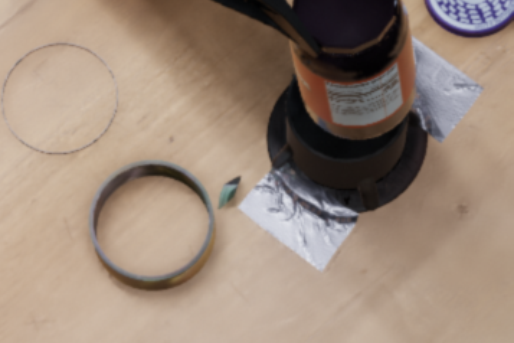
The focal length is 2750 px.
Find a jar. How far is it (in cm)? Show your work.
Position in the image: (354, 59)
Endpoints: (292, 56), (411, 37)
Apparent size = sqrt((411 - 292)^2 + (56 - 37)^2) = 121 px
Physical size ≈ 7.0 cm
Distance = focal length * physical size / apparent size = 2750 * 7.0 / 121 = 159.1 cm
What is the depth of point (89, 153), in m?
1.84
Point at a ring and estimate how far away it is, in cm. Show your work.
Position in the image: (120, 274)
Endpoints: (132, 162), (173, 288)
Apparent size = sqrt((173 - 132)^2 + (288 - 162)^2) = 133 px
Physical size ≈ 8.6 cm
Distance = focal length * physical size / apparent size = 2750 * 8.6 / 133 = 177.8 cm
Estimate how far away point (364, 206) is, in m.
1.80
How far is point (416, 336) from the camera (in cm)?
177.9
